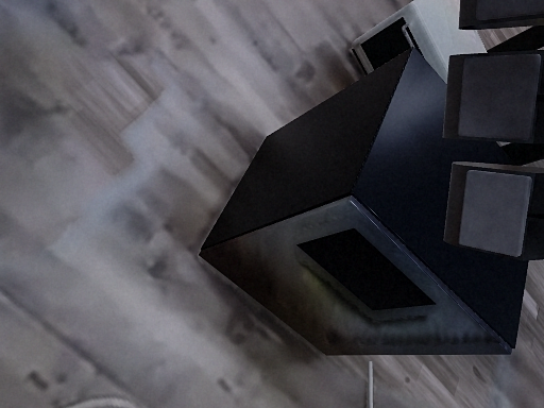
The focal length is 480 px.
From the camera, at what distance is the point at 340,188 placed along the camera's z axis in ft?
2.350

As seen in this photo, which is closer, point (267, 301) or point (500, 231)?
point (500, 231)

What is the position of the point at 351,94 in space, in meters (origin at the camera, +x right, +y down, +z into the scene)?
(0.156, -0.217, 0.952)

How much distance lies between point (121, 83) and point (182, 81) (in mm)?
150

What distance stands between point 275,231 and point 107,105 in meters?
0.469

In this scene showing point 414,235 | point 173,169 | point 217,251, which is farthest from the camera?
point 173,169

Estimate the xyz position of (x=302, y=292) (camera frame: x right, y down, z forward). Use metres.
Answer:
(0.060, 0.177, 0.962)

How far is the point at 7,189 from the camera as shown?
33.79 inches

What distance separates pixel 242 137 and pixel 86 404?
2.215 ft

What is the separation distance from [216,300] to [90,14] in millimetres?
673

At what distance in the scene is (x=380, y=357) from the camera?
1294 millimetres

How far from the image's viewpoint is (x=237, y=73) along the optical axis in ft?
4.068

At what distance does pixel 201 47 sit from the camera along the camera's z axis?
119.2 cm

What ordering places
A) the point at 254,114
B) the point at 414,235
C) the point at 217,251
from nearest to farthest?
the point at 414,235, the point at 217,251, the point at 254,114

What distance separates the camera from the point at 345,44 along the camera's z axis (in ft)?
5.044

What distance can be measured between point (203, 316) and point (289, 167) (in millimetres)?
365

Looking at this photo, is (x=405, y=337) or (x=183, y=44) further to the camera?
(x=183, y=44)

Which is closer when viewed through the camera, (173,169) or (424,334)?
(424,334)

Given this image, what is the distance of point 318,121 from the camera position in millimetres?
995

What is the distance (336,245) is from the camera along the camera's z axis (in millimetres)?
778

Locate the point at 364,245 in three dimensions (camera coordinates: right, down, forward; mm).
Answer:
(144, 65, 744)

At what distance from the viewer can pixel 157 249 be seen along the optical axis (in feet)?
3.271

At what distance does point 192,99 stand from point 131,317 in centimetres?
51.8
